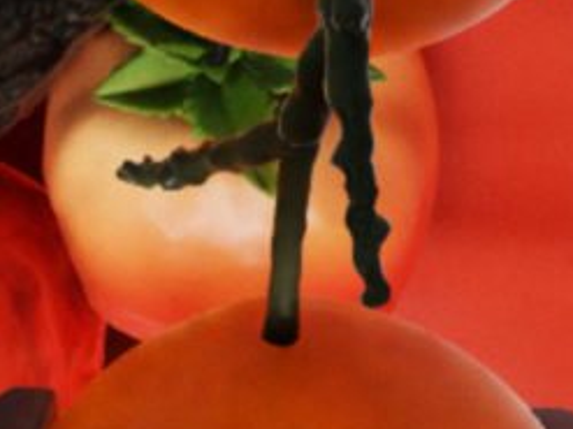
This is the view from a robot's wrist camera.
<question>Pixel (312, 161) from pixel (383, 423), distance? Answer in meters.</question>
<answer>About 0.020m</answer>
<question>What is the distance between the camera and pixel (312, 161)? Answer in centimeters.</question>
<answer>About 8.1cm</answer>
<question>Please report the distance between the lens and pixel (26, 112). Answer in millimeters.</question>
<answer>About 179mm</answer>
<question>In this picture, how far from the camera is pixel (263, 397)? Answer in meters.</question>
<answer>About 0.088m</answer>
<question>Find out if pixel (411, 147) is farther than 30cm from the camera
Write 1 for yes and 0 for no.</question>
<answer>0</answer>
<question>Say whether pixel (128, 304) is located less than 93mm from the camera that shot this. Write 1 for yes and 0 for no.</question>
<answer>0</answer>
